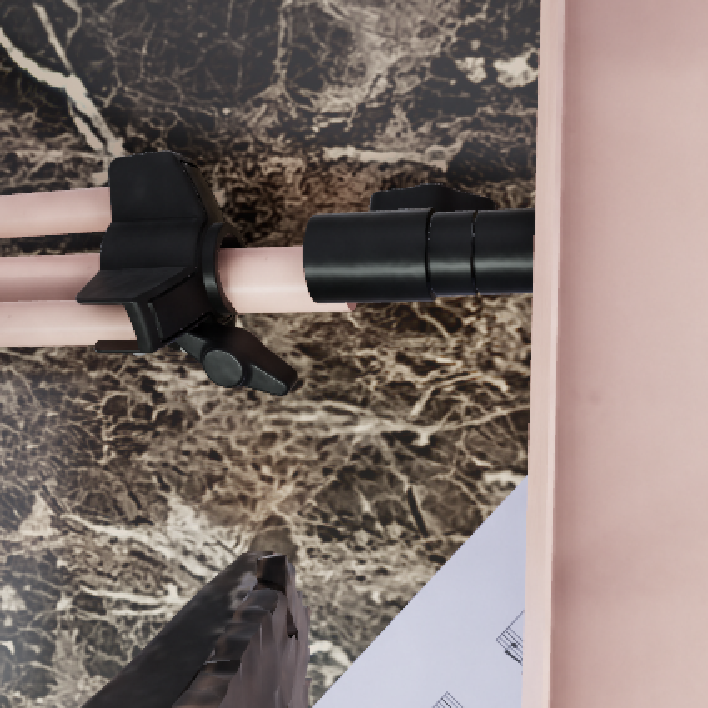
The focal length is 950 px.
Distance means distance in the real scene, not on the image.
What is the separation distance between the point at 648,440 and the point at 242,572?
13.8 cm

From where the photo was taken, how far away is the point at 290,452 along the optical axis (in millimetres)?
315

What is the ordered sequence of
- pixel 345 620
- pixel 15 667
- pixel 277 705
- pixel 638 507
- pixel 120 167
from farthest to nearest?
pixel 15 667 > pixel 345 620 > pixel 120 167 > pixel 638 507 > pixel 277 705

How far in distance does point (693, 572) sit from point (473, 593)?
0.362 ft

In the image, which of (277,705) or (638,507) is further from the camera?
(638,507)

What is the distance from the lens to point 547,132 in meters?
0.186

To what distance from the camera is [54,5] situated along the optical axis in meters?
0.354

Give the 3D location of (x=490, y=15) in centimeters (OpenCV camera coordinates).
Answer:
(4.5, -10.9, 31.0)

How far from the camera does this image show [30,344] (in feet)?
0.915

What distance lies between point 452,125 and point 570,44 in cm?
9.5

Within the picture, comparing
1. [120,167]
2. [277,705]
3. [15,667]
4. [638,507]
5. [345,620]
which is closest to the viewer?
[277,705]

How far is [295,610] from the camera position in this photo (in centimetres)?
8.1

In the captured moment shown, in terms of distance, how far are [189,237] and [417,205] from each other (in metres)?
0.064

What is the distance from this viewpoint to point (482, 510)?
0.296 meters

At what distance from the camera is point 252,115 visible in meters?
0.330

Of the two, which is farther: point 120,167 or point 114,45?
point 114,45

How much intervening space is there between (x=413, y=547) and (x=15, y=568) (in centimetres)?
14.1

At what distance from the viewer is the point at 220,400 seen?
12.74 inches

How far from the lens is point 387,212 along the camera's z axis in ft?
0.825

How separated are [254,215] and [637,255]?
0.155 m

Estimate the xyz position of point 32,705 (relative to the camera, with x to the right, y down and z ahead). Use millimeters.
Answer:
(-109, 121, 332)

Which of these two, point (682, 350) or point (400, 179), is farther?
point (400, 179)

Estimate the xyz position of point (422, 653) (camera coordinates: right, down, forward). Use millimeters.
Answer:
(22, 96, 295)
